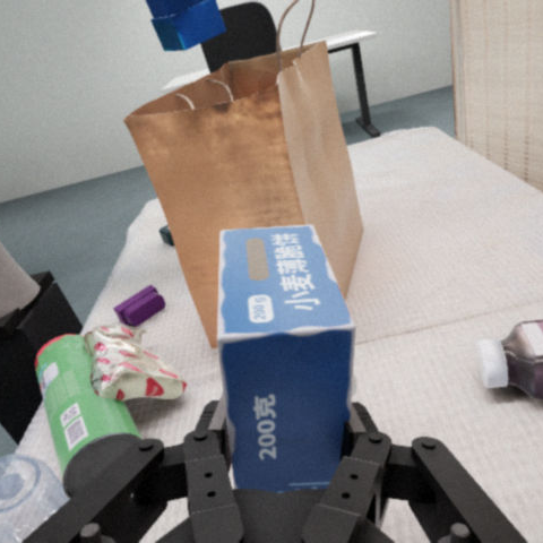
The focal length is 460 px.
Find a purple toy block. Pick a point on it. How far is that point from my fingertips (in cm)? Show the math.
Where the fingertips would meet: pixel (286, 413), depth ≈ 20.9 cm
Purple toy block: pixel (147, 300), depth ≈ 64.1 cm
Ahead = object depth - fingertip depth = 64.1 - 20.9 = 43.2 cm
Right of the fingertips ≈ -20.9 cm
Down from the fingertips ≈ -2.5 cm
Distance = √(ahead² + right² + down²) = √(43.2² + (-20.9)² + (-2.5)²) = 48.1 cm
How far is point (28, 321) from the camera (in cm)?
73.8
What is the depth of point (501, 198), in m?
0.714
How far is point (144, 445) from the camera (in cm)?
16.1
